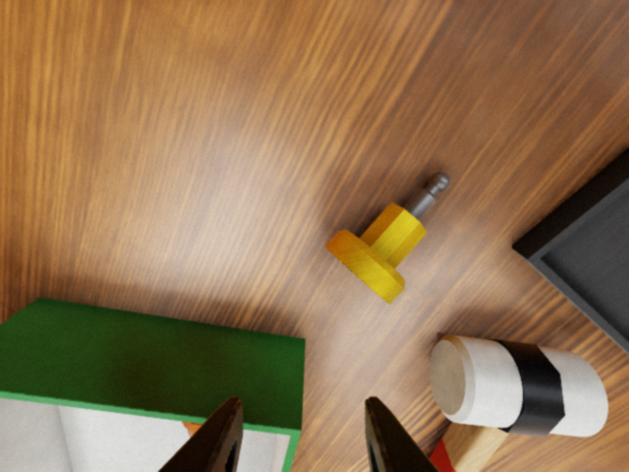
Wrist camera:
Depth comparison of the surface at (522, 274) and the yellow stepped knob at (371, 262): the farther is the surface at (522, 274).
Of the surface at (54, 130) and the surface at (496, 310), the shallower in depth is the surface at (54, 130).
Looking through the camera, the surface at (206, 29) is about 113 mm away.
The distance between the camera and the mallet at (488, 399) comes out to 136 mm.
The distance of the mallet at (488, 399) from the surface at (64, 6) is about 238 mm.
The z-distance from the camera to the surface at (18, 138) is 129 mm.
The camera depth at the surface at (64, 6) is 110 mm.
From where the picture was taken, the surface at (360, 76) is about 119 mm away.
